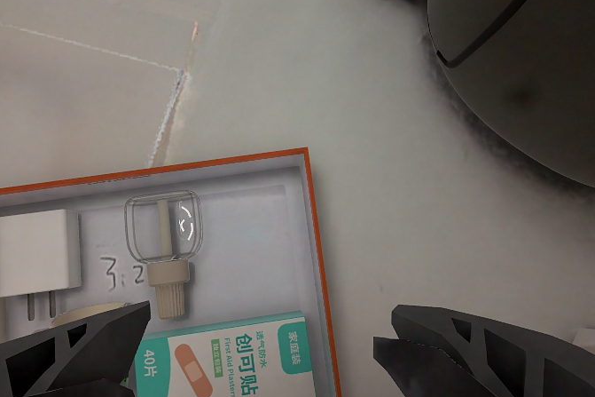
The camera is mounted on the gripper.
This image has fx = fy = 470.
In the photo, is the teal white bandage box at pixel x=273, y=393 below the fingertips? Yes.
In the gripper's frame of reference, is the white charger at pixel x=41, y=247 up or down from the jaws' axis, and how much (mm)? 40 millimetres down.
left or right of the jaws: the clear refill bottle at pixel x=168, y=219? Left.
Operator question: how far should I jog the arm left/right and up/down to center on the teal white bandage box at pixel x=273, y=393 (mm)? 3 millimetres to the right and 112 millimetres down.
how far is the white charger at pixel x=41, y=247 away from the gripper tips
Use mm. 219 millimetres.
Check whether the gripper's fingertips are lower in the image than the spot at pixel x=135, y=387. No.
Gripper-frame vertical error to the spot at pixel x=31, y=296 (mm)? 71 millimetres down.
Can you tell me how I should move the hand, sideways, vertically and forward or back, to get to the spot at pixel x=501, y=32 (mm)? 116 millimetres to the right, 82 millimetres up and 131 millimetres forward.
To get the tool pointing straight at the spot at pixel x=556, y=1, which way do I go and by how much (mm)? 121 millimetres to the right and 92 millimetres up.
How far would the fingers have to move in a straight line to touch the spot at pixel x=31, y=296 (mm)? 231 millimetres.
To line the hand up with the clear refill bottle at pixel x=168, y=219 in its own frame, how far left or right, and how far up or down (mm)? 59 millimetres to the left and 24 millimetres down.
